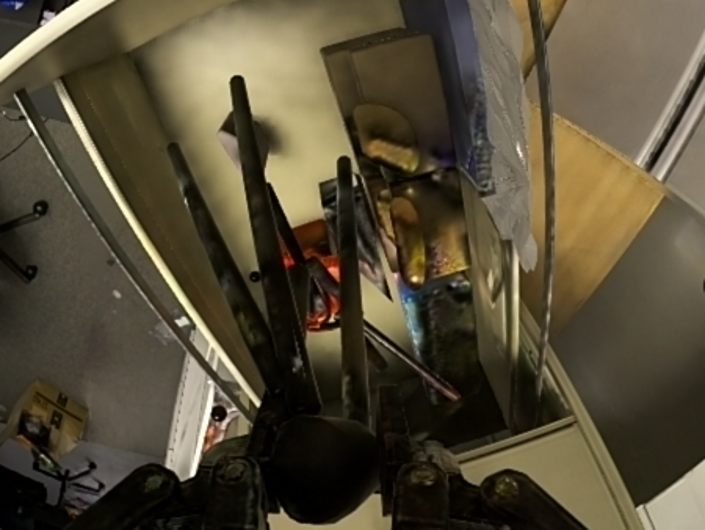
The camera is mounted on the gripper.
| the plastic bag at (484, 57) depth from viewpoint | 10.9 inches |
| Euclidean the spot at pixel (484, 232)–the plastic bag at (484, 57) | 9.2 inches |
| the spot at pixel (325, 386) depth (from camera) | 28.1 inches |
